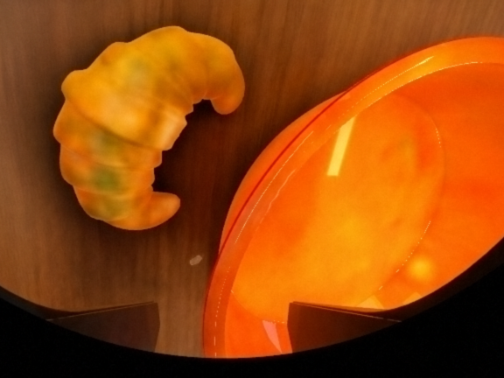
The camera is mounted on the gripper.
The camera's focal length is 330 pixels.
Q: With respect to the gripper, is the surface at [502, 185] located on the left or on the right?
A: The surface at [502, 185]? right.
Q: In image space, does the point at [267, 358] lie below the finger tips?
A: Yes.
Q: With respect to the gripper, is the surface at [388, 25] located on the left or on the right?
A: The surface at [388, 25]? right.
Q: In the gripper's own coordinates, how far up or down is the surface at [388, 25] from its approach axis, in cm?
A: The gripper should go 9.4 centimeters up.
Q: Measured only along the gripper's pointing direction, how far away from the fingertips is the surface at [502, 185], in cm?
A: 4.9 centimeters or so.
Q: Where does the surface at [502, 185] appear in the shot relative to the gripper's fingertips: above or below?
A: In the shot, the surface at [502, 185] is above the gripper's fingertips.
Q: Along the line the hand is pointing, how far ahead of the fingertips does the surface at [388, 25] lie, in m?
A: That'd be 0.049 meters.
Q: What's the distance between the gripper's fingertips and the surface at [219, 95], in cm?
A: My estimate: 7.6 centimeters.
